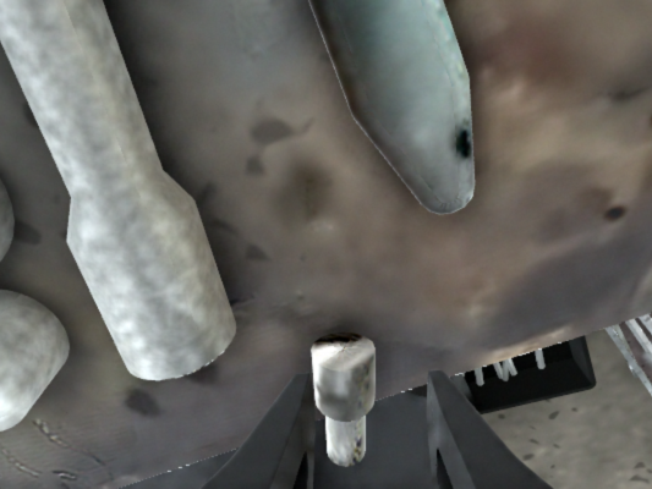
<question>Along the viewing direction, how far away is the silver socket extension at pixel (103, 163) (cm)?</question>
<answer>Roughly 8.4 cm.</answer>
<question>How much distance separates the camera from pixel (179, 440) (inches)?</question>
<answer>I'd estimate 5.4 in.</answer>
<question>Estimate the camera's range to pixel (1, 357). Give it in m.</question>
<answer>The camera is 0.105 m from pixel (1, 357).</answer>
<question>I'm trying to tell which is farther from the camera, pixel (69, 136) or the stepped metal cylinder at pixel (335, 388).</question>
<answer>The stepped metal cylinder at pixel (335, 388) is further away.</answer>
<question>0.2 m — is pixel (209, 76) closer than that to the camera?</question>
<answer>Yes</answer>
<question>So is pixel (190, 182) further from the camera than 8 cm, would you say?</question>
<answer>Yes</answer>
